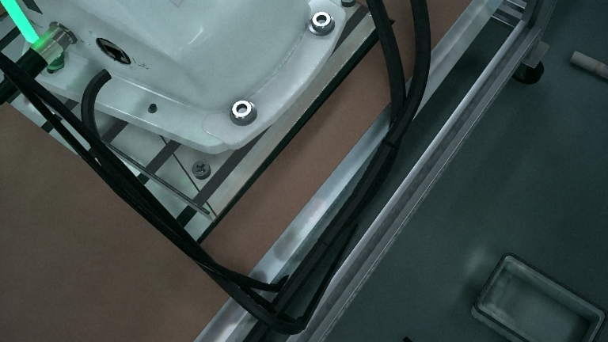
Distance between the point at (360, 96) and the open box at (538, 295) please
Approximately 0.806 m.
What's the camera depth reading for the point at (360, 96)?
Approximately 0.409 m.
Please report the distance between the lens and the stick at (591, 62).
Approximately 1.249 m.
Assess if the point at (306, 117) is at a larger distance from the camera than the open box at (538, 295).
No.
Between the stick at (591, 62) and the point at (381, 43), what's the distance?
Approximately 0.999 m.
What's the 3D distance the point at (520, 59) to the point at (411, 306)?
Approximately 0.469 m.
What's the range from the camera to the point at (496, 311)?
Approximately 1.072 m.
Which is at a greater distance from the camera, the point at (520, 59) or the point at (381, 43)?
The point at (520, 59).
